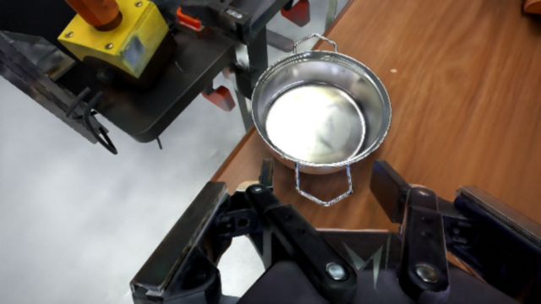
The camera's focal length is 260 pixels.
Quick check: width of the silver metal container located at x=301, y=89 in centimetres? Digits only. 9.9
